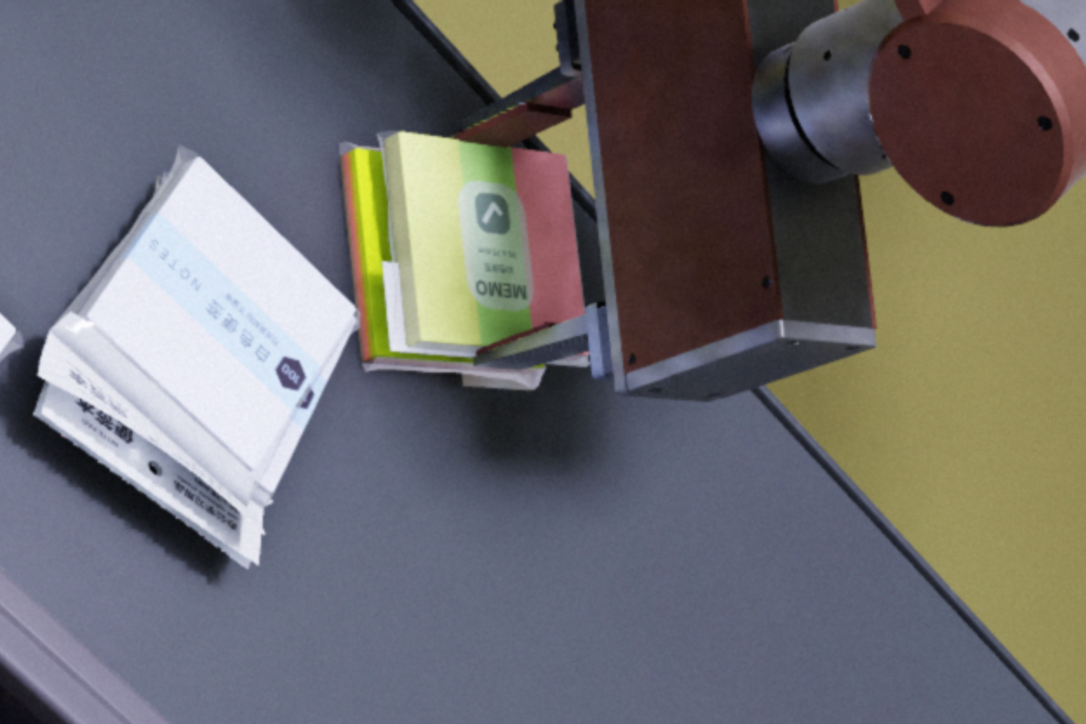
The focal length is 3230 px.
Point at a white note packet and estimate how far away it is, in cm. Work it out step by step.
Pixel: (220, 355)
Endpoints: (108, 257), (306, 397)
Span in pixels = √((306 - 108)² + (397 - 257)²) = 242 px
Physical span ≈ 8.3 cm
Distance = focal length × physical span / span in pixels = 3230 × 8.3 / 242 = 110.8 cm
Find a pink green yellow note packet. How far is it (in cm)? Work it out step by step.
Pixel: (458, 272)
Endpoints: (477, 144), (485, 346)
Span in pixels = √((485 - 477)² + (346 - 144)²) = 202 px
Physical span ≈ 7.6 cm
Distance = focal length × physical span / span in pixels = 3230 × 7.6 / 202 = 121.5 cm
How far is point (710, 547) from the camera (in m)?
1.255
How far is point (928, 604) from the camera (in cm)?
133.1
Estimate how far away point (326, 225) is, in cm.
116.0
